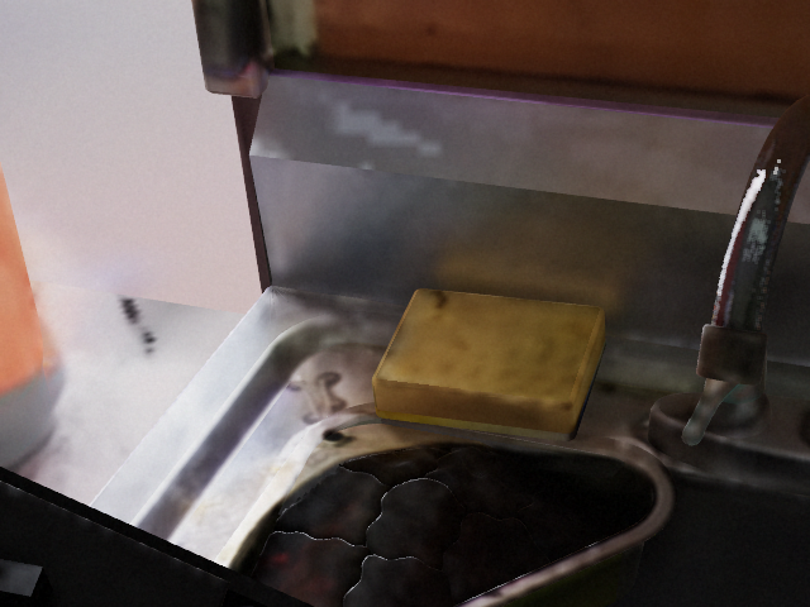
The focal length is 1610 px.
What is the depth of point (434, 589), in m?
0.69
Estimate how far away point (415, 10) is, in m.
0.79
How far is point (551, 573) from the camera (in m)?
0.68
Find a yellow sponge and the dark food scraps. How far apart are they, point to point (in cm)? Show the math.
Yellow sponge: at (498, 374), depth ≈ 75.8 cm
Dark food scraps: at (419, 505), depth ≈ 72.4 cm
Offset in the image plane ≈ 6.8 cm
Depth offset = 75.8 - 72.4 = 3.4 cm
Straight-line distance = √(offset in the image plane² + depth offset²) = √(6.8² + 3.4²) = 7.6 cm
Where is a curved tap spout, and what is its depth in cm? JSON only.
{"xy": [756, 224], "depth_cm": 53.3}
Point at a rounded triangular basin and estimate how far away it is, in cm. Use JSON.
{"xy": [595, 567], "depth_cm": 70.5}
